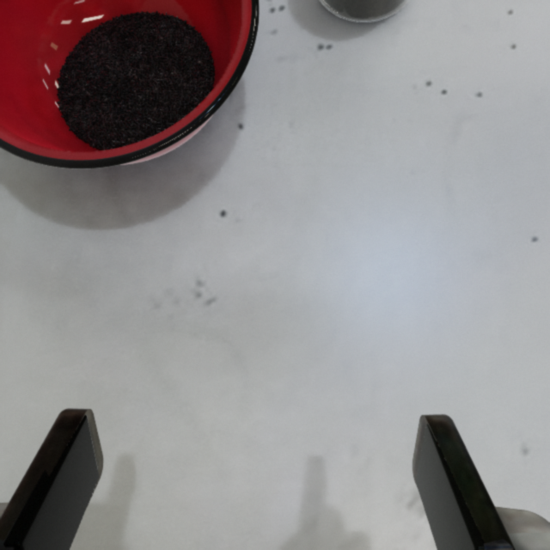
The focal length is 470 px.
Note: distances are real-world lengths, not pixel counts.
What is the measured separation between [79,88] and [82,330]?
142mm

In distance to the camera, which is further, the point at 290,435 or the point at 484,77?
the point at 484,77

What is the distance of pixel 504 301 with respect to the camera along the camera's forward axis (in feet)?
0.824

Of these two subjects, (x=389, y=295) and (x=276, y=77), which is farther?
(x=276, y=77)

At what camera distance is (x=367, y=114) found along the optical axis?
0.907 feet

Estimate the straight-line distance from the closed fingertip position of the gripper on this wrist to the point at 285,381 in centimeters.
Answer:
11.2

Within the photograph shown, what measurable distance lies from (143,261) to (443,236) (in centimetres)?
16.7

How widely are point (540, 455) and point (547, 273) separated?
0.093m

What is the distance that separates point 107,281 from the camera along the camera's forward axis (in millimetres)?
264

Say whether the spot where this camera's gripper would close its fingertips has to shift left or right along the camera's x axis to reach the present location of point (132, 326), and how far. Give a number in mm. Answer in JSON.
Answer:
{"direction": "left", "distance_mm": 73}

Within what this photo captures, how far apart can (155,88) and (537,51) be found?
22.5 centimetres

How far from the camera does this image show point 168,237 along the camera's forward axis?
0.267 m

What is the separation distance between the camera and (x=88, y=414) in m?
0.119

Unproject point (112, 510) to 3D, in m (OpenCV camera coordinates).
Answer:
(-0.082, 0.119, 0.239)

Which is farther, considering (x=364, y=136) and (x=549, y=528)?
(x=364, y=136)

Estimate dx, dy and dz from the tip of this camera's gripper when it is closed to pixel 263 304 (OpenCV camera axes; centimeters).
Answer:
(-0.2, -2.2, 11.9)

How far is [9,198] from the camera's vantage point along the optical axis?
10.89 inches

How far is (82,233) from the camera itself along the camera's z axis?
0.270 m

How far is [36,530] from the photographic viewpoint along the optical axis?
0.306ft

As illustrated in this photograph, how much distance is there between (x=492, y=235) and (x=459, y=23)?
0.133 m

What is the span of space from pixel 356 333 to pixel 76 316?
0.153 meters

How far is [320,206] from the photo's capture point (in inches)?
10.49

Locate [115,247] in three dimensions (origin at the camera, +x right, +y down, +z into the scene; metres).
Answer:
(-0.090, -0.016, 0.268)

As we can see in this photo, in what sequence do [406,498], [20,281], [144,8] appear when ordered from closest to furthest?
[406,498]
[20,281]
[144,8]

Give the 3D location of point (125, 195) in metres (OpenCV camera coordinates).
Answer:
(-0.087, -0.046, 0.274)

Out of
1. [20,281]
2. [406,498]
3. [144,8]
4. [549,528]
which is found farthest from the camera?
[144,8]

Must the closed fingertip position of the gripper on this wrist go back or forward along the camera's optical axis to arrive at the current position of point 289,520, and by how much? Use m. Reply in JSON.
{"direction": "forward", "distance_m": 0.097}
